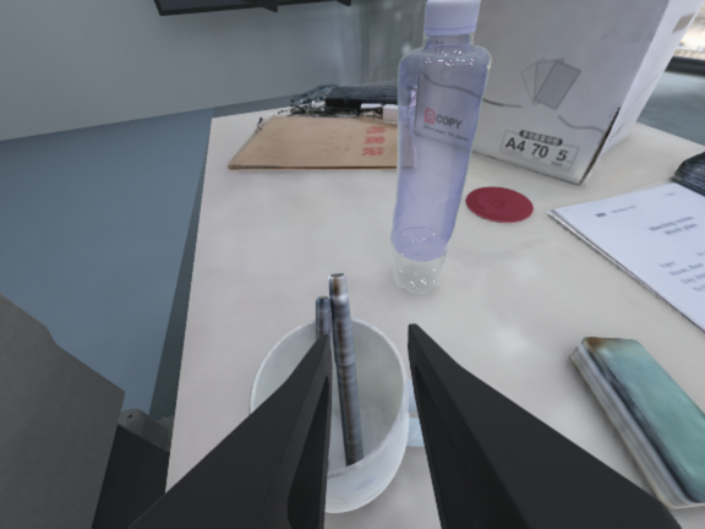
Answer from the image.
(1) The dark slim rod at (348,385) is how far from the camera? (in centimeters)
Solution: 17.7
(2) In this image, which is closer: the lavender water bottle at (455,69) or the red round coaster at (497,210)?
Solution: lavender water bottle
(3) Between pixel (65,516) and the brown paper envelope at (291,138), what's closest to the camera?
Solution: pixel (65,516)
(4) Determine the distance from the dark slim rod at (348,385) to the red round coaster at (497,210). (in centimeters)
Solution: 34.5
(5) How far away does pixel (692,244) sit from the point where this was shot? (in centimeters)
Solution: 34.0
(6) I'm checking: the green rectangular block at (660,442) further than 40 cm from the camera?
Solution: no
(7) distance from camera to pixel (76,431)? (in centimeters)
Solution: 29.0
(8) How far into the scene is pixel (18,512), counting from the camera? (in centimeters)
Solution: 22.5
